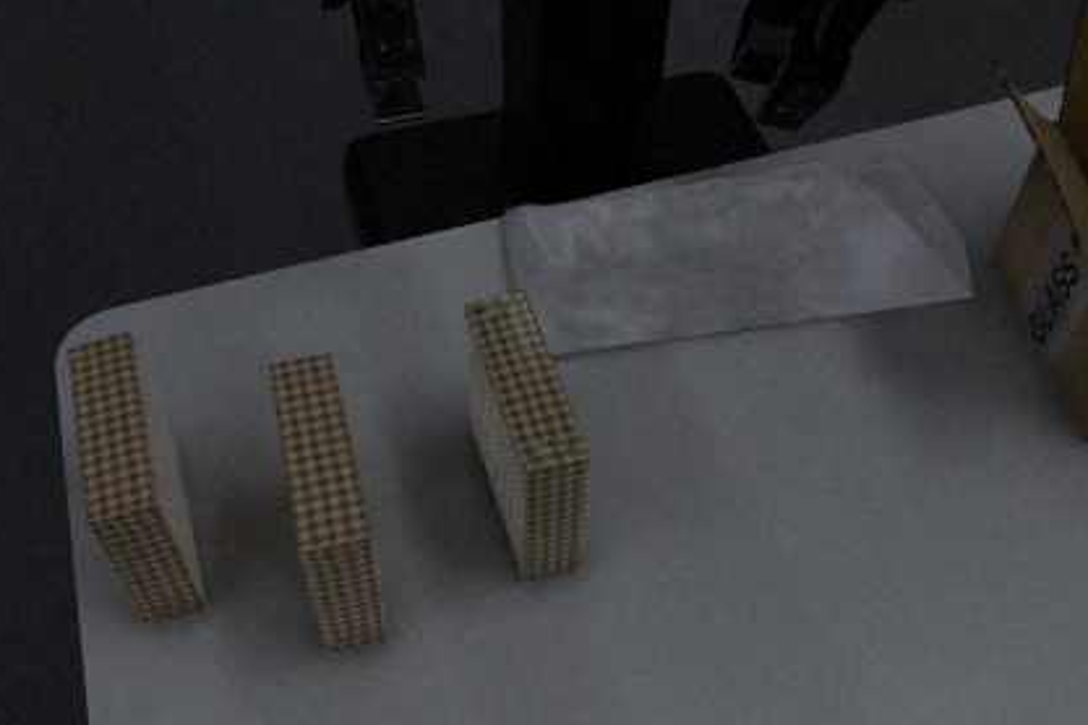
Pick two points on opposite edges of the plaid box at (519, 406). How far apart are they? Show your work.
Physical span ≈ 14.0 cm
Opposite edges: (483, 300), (575, 570)
Span in pixels = √((575 - 483)² + (570 - 300)²) = 285 px
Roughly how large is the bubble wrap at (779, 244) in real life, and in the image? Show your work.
Physical span ≈ 27.1 cm
Opposite edges: (511, 283), (949, 220)
Span in pixels = √((949 - 511)² + (283 - 220)²) = 443 px
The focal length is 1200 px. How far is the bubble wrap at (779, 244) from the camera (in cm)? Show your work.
Distance from the camera = focal length × physical span / span in pixels = 1200 × 27.1 / 443 = 73.4 cm
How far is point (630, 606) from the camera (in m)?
0.583
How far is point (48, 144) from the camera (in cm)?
202.6
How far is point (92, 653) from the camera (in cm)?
57.8
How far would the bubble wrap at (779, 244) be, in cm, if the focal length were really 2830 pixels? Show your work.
Distance from the camera = focal length × physical span / span in pixels = 2830 × 27.1 / 443 = 173.1 cm
